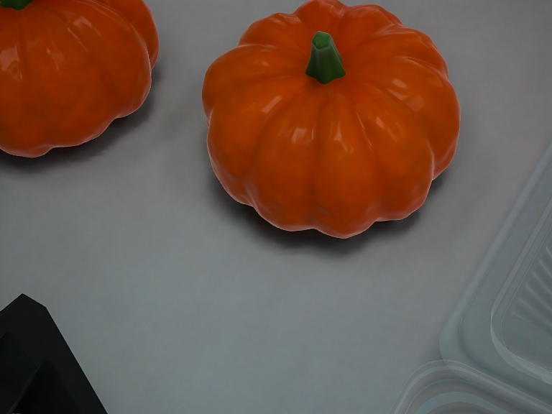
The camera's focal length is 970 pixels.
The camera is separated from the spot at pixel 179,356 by 32.3 centimeters.
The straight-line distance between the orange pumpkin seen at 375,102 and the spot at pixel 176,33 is 13.5 centimeters.
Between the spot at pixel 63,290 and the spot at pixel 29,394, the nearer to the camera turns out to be the spot at pixel 29,394.
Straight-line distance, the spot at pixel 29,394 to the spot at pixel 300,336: 11.9 centimeters.
